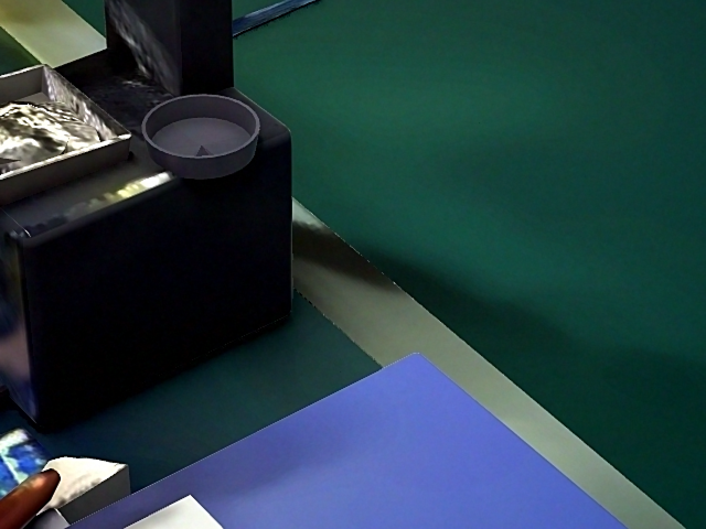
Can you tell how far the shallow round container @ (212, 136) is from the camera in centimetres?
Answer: 89.1 cm
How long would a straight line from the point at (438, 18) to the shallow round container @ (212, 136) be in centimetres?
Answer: 31.4 cm
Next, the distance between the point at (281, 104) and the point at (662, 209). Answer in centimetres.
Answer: 20.5 cm
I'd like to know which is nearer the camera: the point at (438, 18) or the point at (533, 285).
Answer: the point at (533, 285)
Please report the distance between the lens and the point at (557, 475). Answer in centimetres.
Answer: 73.4 cm
